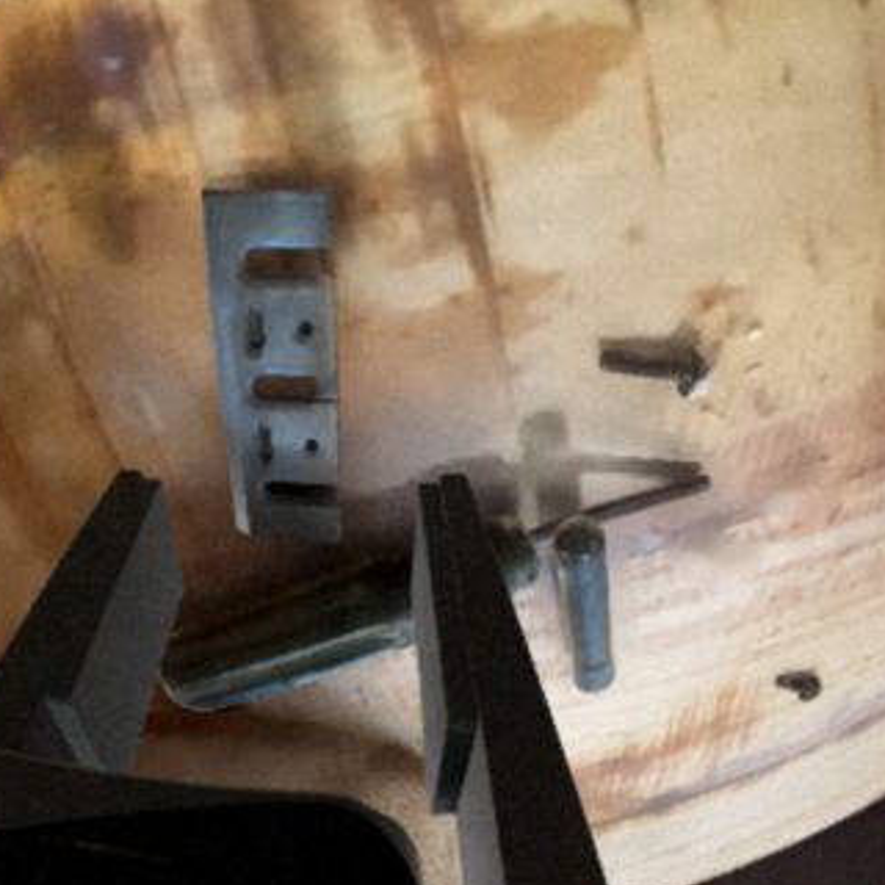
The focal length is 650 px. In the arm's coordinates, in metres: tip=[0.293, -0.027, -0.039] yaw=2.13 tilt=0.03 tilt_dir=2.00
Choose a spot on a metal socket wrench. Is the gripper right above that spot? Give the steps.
Metal socket wrench: pixel (595, 662)
Going straight down, the gripper lands at: (306, 386)
Offset right in the picture: about 0.079 m
Offset up in the picture: about -0.081 m
Picture right, in the arm's axes = (cos(yaw), sin(yaw)) = (cos(2.13), sin(2.13)) = (-0.531, 0.848)
Picture up, in the arm's axes = (-sin(yaw), cos(yaw)) = (-0.848, -0.531)
Move = offset right * picture right + offset up * picture up = 0.079 * (-0.531, 0.848) + (-0.081) * (-0.848, -0.531) = (0.027, 0.110) m
Target = tip + move = (0.293, -0.027) + (0.027, 0.110) = (0.320, 0.083) m
Distance to move = sqrt(0.027^2 + 0.110^2) = 0.113 m
Lined up (within 0.02 m)? 0.113 >= 0.02, so no
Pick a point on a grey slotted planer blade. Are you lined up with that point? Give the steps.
Grey slotted planer blade: pixel (289, 333)
Going straight down, the gripper lands at: (306, 386)
Offset right in the picture: about -0.003 m
Offset up in the picture: about 0.015 m
Picture right, in the arm's axes = (cos(yaw), sin(yaw)) = (cos(2.13), sin(2.13)) = (-0.531, 0.848)
Picture up, in the arm's axes = (-sin(yaw), cos(yaw)) = (-0.848, -0.531)
Move = offset right * picture right + offset up * picture up = -0.003 * (-0.531, 0.848) + 0.015 * (-0.848, -0.531) = (-0.011, -0.011) m
Target = tip + move = (0.293, -0.027) + (-0.011, -0.011) = (0.282, -0.038) m
Distance to move = sqrt((-0.011)^2 + (-0.011)^2) = 0.016 m
Lined up (within 0.02 m)? 0.016 < 0.02, so yes
